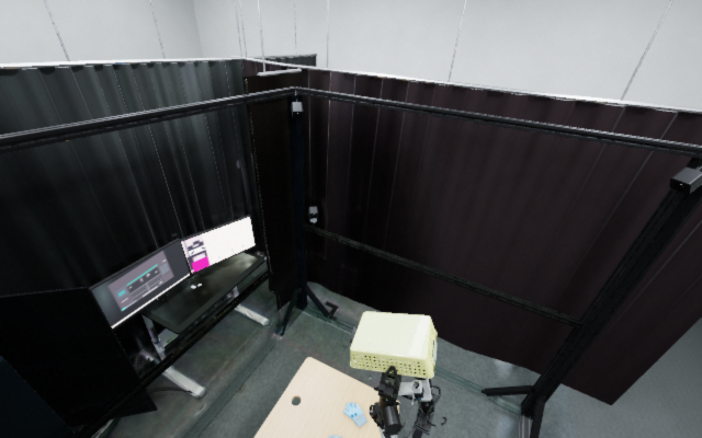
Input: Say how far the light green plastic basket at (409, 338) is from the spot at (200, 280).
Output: 1.69m
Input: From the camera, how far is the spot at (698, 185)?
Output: 1.13m
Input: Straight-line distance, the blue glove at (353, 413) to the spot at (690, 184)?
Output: 1.75m
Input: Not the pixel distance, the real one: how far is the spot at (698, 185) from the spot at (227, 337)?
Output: 3.03m
